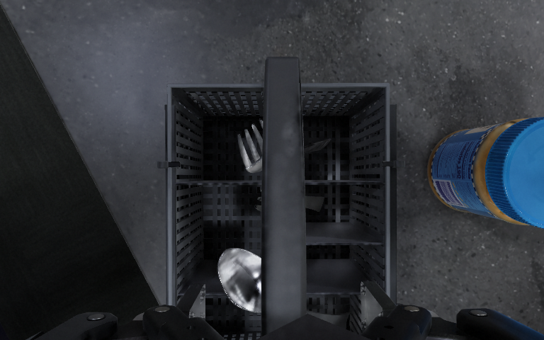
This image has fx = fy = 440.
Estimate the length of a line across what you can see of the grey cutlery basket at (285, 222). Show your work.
Real span: about 15.4 cm
Opposite edges: (165, 201), (396, 193)
Span in the image = sqrt((396 - 165)^2 + (201 - 193)^2) = 231 px
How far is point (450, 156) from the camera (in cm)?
35.7
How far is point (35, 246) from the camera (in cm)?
136.6
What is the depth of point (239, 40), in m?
0.41
